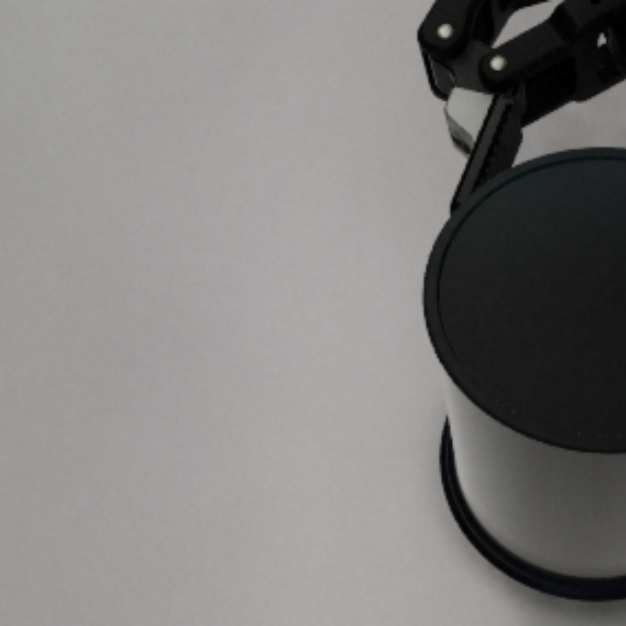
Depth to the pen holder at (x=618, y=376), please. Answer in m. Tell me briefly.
The distance between the lens and the pen holder at (x=618, y=376) is 0.230 metres.
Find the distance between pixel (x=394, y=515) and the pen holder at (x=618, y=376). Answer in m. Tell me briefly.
The 3D distance between pixel (x=394, y=515) and the pen holder at (x=618, y=376) comes to 0.118 metres.
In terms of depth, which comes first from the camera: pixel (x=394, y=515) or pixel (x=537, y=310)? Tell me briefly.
Between pixel (x=394, y=515) and pixel (x=537, y=310), the one closer to the camera is pixel (x=537, y=310).
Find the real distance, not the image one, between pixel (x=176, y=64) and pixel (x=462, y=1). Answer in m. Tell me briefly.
The real-world distance between pixel (x=176, y=64) and pixel (x=462, y=1) is approximately 0.187 metres.
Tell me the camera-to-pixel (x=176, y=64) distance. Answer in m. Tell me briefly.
The estimated depth of pixel (x=176, y=64) from the camera is 0.451 metres.
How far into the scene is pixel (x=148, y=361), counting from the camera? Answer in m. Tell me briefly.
From the lens, pixel (x=148, y=361) is about 0.376 metres away.
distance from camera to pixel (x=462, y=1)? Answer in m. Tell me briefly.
The camera sees pixel (x=462, y=1) at a depth of 0.294 metres.
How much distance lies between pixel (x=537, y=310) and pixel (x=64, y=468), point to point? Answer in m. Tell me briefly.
Measured point to point, pixel (x=537, y=310) and pixel (x=64, y=468) are 0.186 metres apart.
